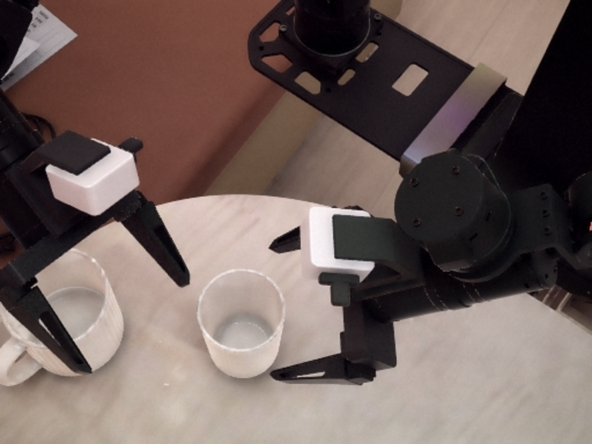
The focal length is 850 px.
Say the depth of the white cup without handle @ x=227, y=322.
A: 0.789 meters
B: 0.473 meters
C: 0.283 meters
=> A
Say the depth of the black cables @ x=51, y=127.
A: 0.650 meters
B: 2.255 meters
C: 1.210 meters
D: 4.200 meters
=> C
Say the depth of pixel x=186, y=256.
A: 0.827 meters
B: 0.146 meters
C: 0.464 meters
D: 0.261 meters
=> A
Say the depth of pixel x=372, y=411.
A: 0.765 meters
B: 1.453 meters
=> A
Say the depth of pixel x=488, y=259.
A: 0.275 meters
B: 0.511 meters
=> B
Say the depth of pixel x=234, y=327.
A: 1.489 meters
B: 2.805 meters
C: 0.790 meters
=> C
